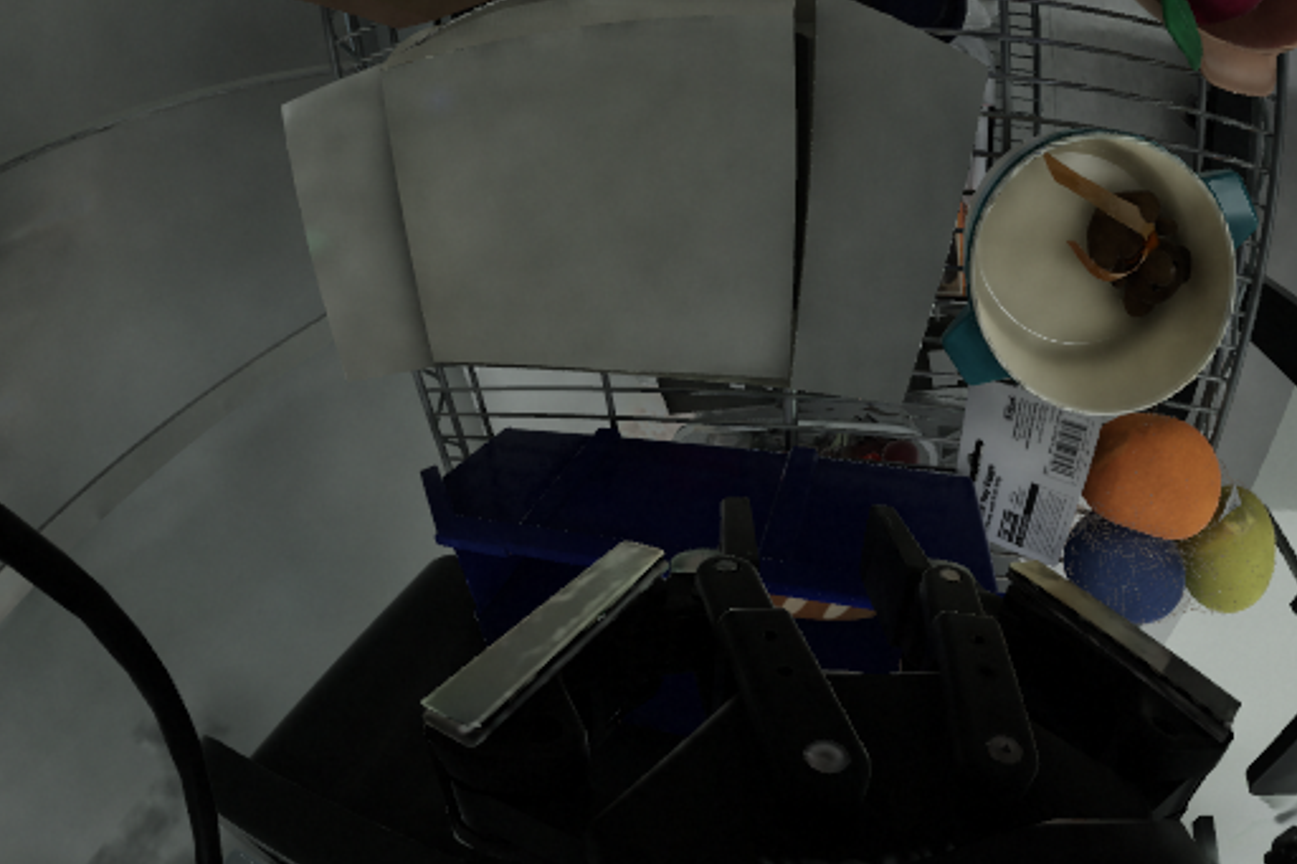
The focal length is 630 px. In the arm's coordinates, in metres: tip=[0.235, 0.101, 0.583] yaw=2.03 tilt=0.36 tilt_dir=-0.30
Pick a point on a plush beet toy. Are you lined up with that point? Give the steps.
Plush beet toy: at (1184, 26)
Where the gripper would land: (870, 205)
Offset right in the picture ≈ 0.114 m
Offset up in the picture ≈ 0.174 m
Picture right, in the arm's axes = (cos(yaw), sin(yaw)) = (cos(2.03), sin(2.03)) = (-0.443, 0.896)
Picture up, in the arm's axes = (-sin(yaw), cos(yaw)) = (-0.896, -0.443)
Move = offset right * picture right + offset up * picture up = 0.114 * (-0.443, 0.896) + 0.174 * (-0.896, -0.443) = (-0.206, 0.025) m
Target = tip + move = (0.235, 0.101) + (-0.206, 0.025) = (0.029, 0.126) m
Length of the move = sqrt((-0.206)^2 + 0.025^2) = 0.208 m
Lined up (within 0.02 m)? 0.208 >= 0.02, so no
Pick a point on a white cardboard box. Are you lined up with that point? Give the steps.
White cardboard box: at (548, 148)
Where the gripper would land: (870, 205)
Offset right in the picture ≈ -0.095 m
Offset up in the picture ≈ 0.093 m
Picture right, in the arm's axes = (cos(yaw), sin(yaw)) = (cos(2.03), sin(2.03)) = (-0.443, 0.896)
Picture up, in the arm's axes = (-sin(yaw), cos(yaw)) = (-0.896, -0.443)
Move = offset right * picture right + offset up * picture up = -0.095 * (-0.443, 0.896) + 0.093 * (-0.896, -0.443) = (-0.041, -0.126) m
Target = tip + move = (0.235, 0.101) + (-0.041, -0.126) = (0.194, -0.025) m
Length of the move = sqrt((-0.041)^2 + (-0.126)^2) = 0.133 m
Lined up (within 0.02 m)? 0.133 >= 0.02, so no
